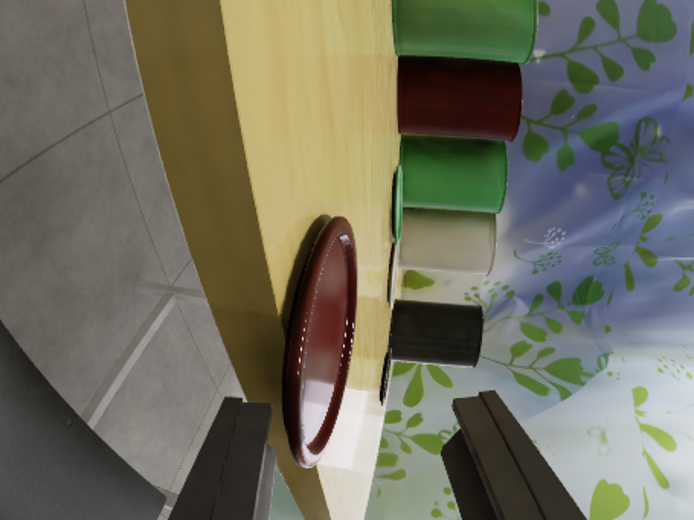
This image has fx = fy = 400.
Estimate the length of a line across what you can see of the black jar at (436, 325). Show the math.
Actual size ~ 9.7 cm
Edge pixels: (433, 364), (438, 301)
Size in pixels = sqrt((438 - 433)**2 + (364 - 301)**2) = 63 px
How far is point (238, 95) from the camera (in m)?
0.065
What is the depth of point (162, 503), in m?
0.505
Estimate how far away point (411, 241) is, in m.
0.534
